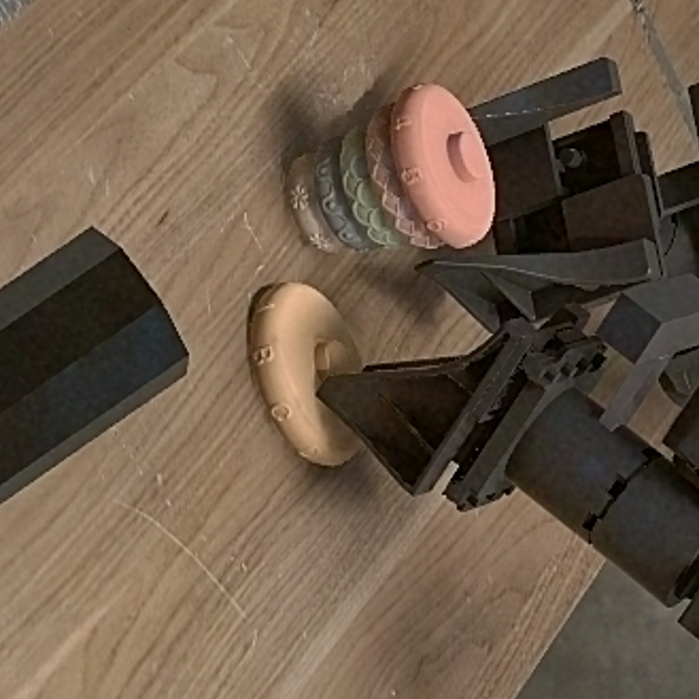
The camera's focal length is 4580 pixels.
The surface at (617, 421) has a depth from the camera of 2.21 m.
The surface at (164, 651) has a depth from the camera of 2.10 m.
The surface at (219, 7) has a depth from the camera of 2.34 m.
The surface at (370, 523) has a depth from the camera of 2.32 m.
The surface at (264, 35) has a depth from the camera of 2.38 m.
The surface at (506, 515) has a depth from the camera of 2.46 m.
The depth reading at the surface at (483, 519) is 2.43 m.
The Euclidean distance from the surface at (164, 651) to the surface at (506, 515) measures 0.40 m.
